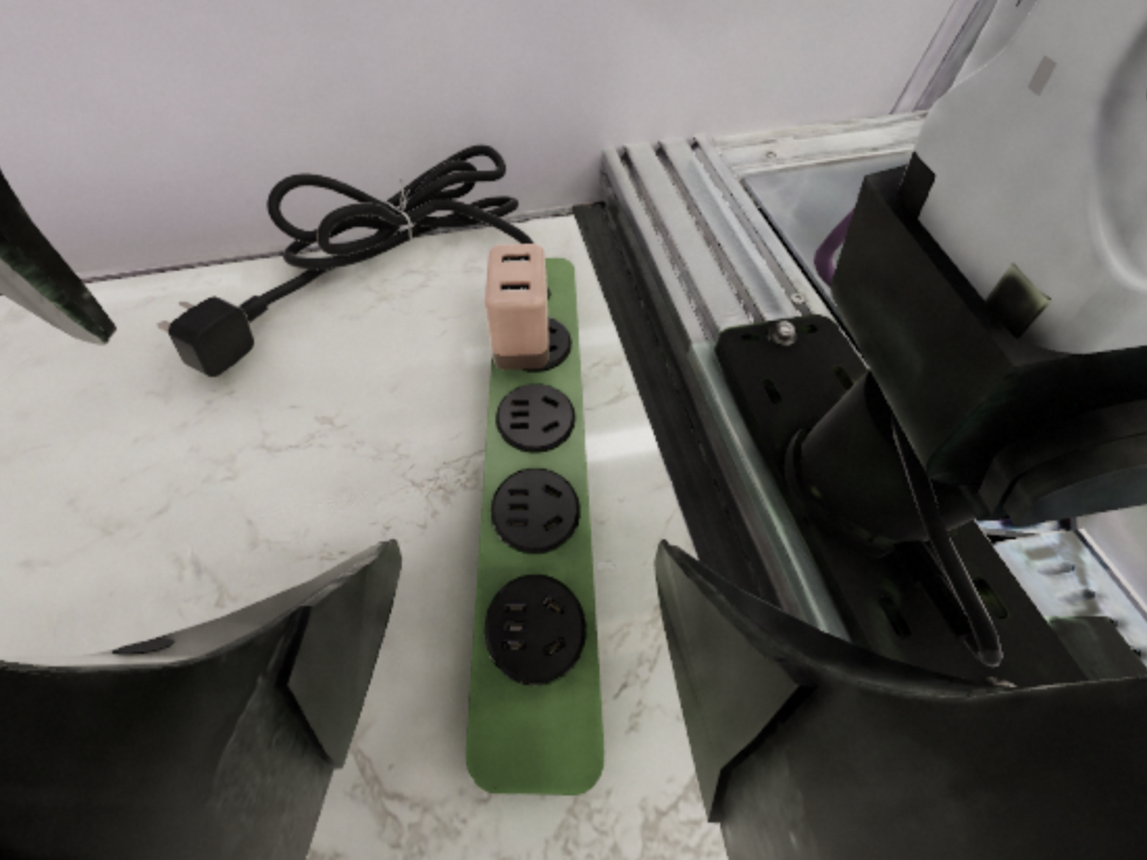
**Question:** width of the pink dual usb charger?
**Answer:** 2.6 centimetres

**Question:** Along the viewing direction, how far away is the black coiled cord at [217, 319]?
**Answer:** 25.8 centimetres

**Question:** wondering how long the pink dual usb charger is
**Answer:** 5.8 centimetres

